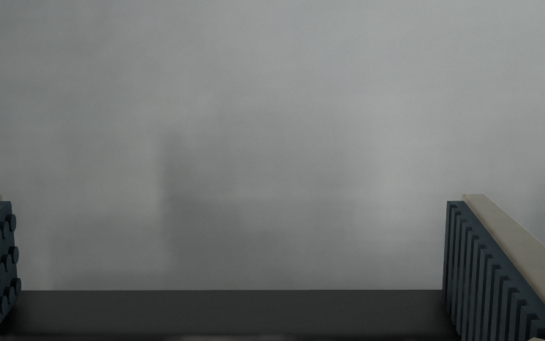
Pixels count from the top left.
Operator: The spot at 74,322 and the spot at 493,273: which is further from the camera?
Robot: The spot at 74,322
Operator: Tell me whether the spot at 499,268 is closer to the camera than the spot at 354,328. (Y/N)
Robot: Y
Operator: How far from the camera would you say the spot at 504,244 is (cm)?
Robot: 12.4 centimeters
Operator: Let me know the depth of the spot at 74,331. Measure in cm.
Robot: 14.5 centimeters
Operator: If you stretched a string from the spot at 74,331 straight to the spot at 354,328, how long would it be (cm)?
Robot: 4.8 centimeters
Operator: depth from camera for the spot at 113,293
Measure in cm.
Robot: 15.7 centimeters
Operator: Now find how far the spot at 74,322 is from the spot at 113,293. Measure in cm.
Robot: 1.1 centimeters
